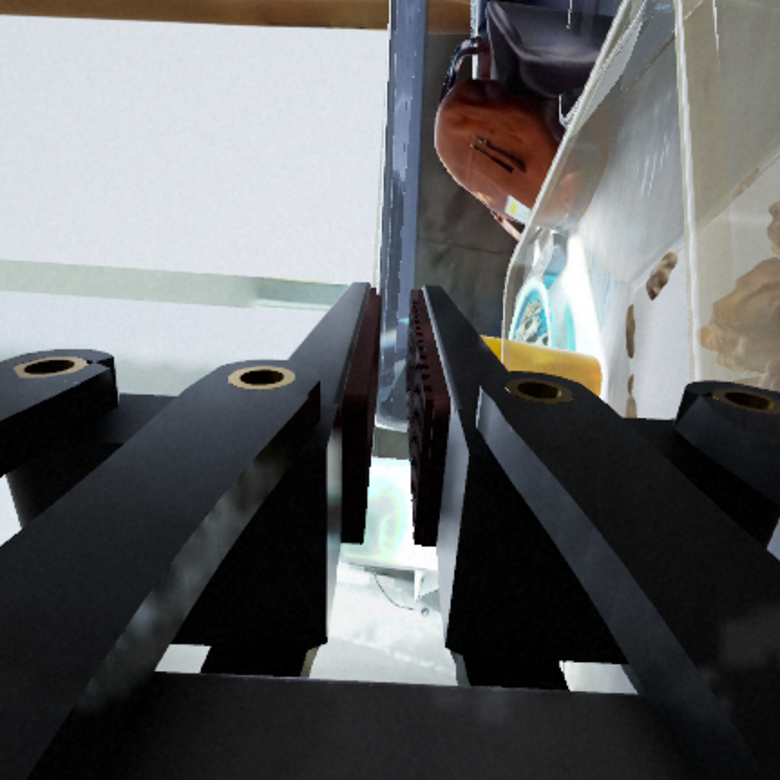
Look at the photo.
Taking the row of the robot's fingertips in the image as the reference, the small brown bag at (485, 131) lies above it.
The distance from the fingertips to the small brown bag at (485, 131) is 42.0 cm.
